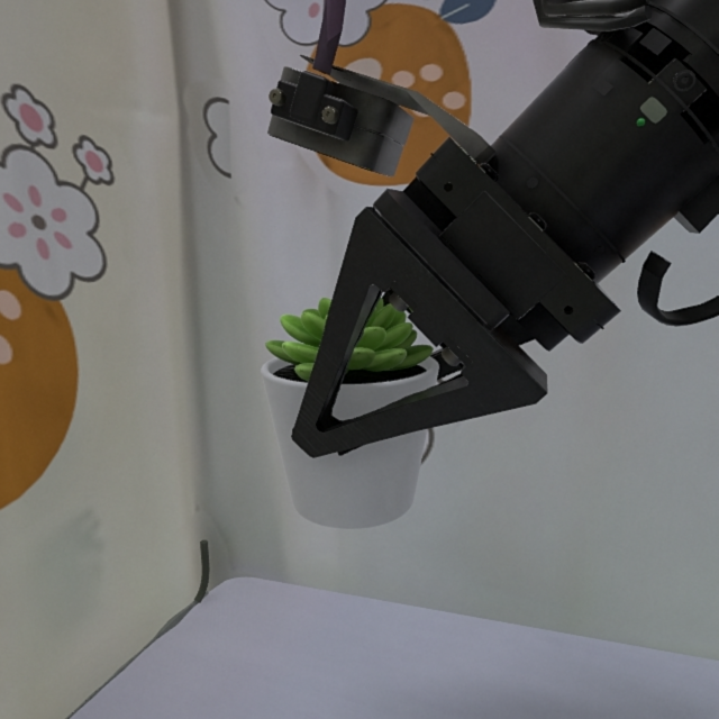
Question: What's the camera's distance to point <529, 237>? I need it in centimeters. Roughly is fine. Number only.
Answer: 16

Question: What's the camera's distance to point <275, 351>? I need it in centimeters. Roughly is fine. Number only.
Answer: 23

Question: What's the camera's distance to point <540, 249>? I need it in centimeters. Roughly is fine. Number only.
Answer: 16

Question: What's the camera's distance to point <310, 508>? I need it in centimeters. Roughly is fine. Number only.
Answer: 23

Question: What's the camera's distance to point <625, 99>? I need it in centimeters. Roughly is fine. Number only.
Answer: 17

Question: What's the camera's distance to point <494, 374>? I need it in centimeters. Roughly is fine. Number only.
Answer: 17

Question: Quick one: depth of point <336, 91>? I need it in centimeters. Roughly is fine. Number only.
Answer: 21

